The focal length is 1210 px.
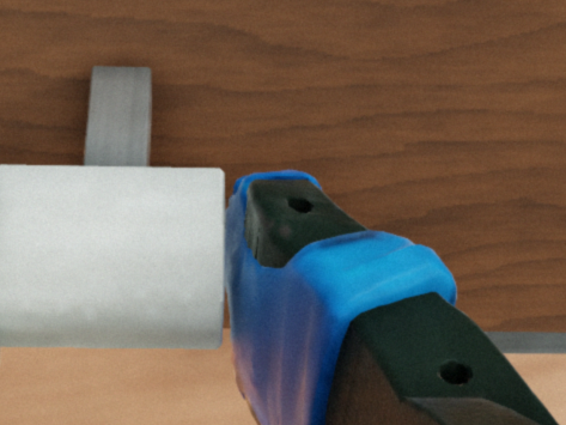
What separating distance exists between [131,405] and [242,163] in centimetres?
10.8

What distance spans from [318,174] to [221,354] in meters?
0.102

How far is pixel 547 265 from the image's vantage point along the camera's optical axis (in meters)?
0.149

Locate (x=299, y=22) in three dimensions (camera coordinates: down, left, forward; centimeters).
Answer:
(-1.8, -0.2, 11.8)

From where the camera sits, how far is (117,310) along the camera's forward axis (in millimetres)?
102

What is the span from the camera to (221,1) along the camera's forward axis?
116 millimetres

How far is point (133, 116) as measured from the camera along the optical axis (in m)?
0.117

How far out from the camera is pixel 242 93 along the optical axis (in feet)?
0.410

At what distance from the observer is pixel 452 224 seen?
0.142m

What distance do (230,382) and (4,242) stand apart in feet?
0.441

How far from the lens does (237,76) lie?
12.3cm

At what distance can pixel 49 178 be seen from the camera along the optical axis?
0.104m

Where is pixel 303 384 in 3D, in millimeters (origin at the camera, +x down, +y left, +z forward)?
(14, -2, 95)

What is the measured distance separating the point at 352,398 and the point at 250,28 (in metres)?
0.044

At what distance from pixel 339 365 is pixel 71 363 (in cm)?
14.6

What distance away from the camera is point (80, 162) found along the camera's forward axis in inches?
5.18

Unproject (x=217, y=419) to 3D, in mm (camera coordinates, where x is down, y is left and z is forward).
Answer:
(40, 13, 231)
